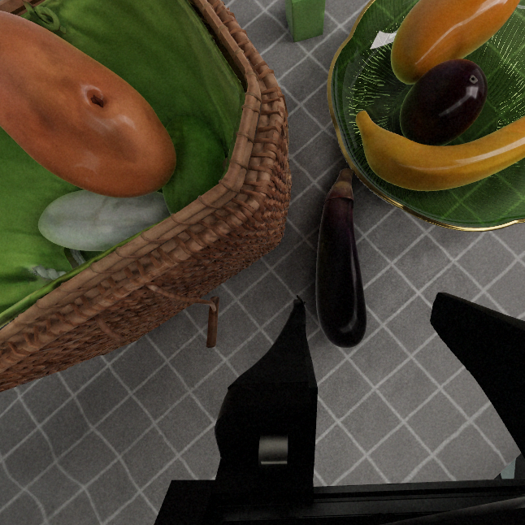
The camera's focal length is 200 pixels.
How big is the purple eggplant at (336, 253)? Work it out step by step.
Actual size ~ 14.1 cm
Endpoints: (330, 189), (345, 347)
Apparent size = sqrt((345 - 330)**2 + (347 - 189)**2) = 159 px
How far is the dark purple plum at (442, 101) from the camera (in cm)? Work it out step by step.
Actual size ~ 5.9 cm
Endpoints: (419, 78), (468, 128)
Apparent size = sqrt((468 - 419)**2 + (128 - 78)**2) = 70 px
Depth = focal length * actual size / apparent size = 200 * 5.9 / 70 = 16.9 cm
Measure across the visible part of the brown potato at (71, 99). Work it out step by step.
Actual size ~ 6.0 cm
Endpoints: (32, 158), (97, 61)
Apparent size = sqrt((97 - 32)**2 + (158 - 61)**2) = 117 px
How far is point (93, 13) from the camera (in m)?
0.113
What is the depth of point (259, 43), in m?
0.230
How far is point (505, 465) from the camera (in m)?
0.185
